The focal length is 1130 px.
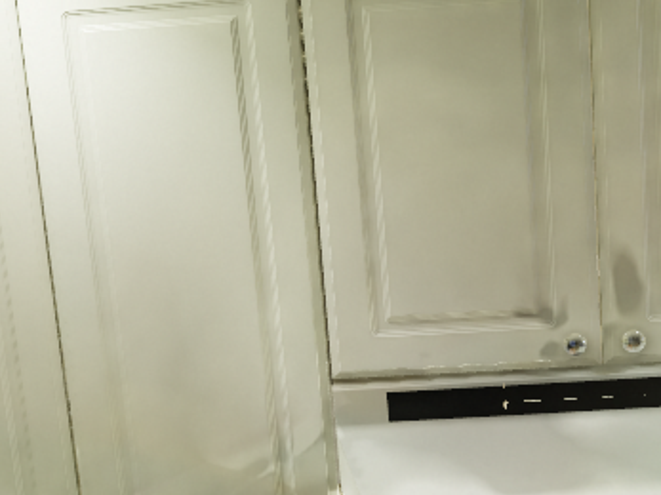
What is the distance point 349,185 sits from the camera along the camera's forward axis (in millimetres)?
1538

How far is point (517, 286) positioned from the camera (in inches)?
61.09

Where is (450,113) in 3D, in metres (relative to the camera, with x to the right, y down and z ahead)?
(0.161, -0.180, 1.504)

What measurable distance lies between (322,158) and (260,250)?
156 mm

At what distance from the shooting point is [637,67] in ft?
4.83

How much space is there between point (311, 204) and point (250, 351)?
0.23 meters

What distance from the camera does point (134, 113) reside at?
1.53 meters

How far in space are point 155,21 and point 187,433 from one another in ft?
1.91

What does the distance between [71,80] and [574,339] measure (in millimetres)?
767

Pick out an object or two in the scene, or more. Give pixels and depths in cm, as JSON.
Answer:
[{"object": "cabinet door", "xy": [218, 337], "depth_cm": 160.1}]

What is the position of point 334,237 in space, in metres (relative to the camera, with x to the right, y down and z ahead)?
(0.005, -0.015, 1.556)

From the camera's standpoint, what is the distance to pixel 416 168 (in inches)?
60.05

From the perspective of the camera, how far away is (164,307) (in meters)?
1.60

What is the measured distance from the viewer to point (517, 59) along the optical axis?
1481 millimetres

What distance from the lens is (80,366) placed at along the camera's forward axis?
1.63 m
